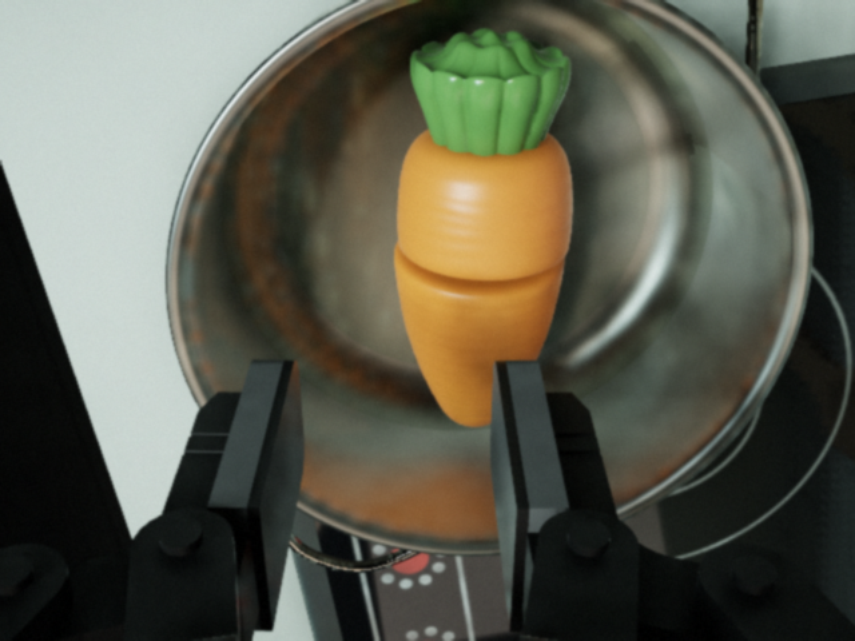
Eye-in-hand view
Measured sideways from the fingers, the position of pixel <834, 255> is 10 centimeters to the right.
Compared with the jaws, pixel <352, 612> is off to the left.
In the eye-in-hand camera, the up/down gap between the gripper's aim and pixel <352, 612> is 12 centimeters down.
The remaining forward travel before the fingers are even with pixel <352, 612> is 8 centimeters.
With respect to the fingers, pixel <294, 98> is located on the left.
Pixel <294, 98> appears at a camera distance of 22 centimeters.
The approach depth from the fingertips to pixel <834, 255> is about 10 centimeters.
